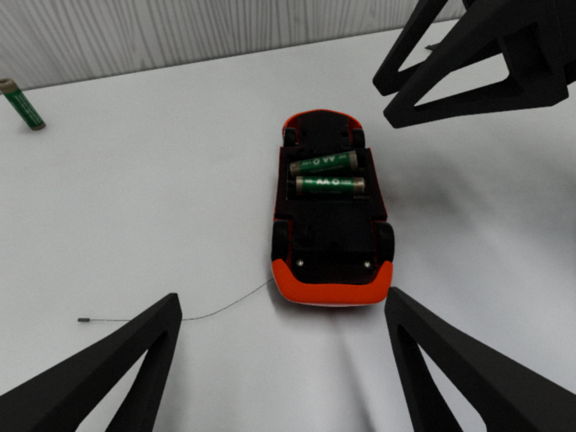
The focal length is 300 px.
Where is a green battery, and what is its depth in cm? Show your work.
Position in the image: (308, 187)
Edges: (295, 185), (365, 186)
Size in pixels = √((365 − 295)² + (186 − 185)²) = 70 px
Physical size ≈ 4.9 cm
Depth = focal length × physical size ÷ size in pixels = 300 × 4.9 ÷ 70 = 21.0 cm
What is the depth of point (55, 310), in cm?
18.6
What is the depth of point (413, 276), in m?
0.200
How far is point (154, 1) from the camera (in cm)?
34.6
